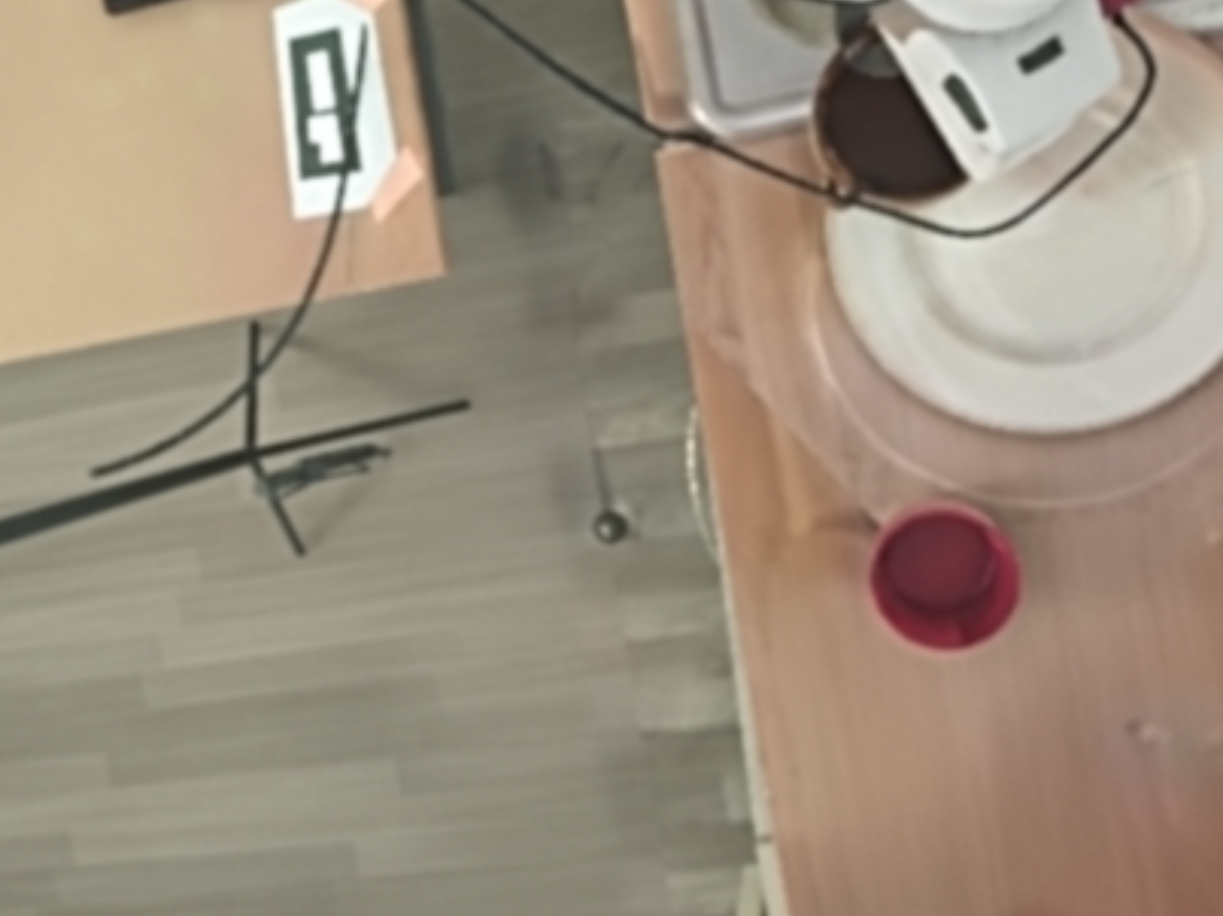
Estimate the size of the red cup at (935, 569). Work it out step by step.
Physical size ≈ 9.1 cm
Edges: (887, 521), (998, 632)
Size in the image = √((998 − 887)² + (632 − 521)²) = 157 px
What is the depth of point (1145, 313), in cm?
82.6
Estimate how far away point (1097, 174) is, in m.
0.83
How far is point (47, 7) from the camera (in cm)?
115.5
